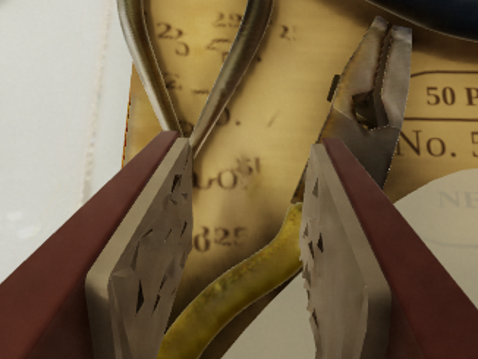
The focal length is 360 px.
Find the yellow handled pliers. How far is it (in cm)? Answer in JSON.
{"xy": [386, 115], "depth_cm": 9.7}
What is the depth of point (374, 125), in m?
0.10
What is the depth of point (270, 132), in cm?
10.7
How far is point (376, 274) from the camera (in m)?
0.03
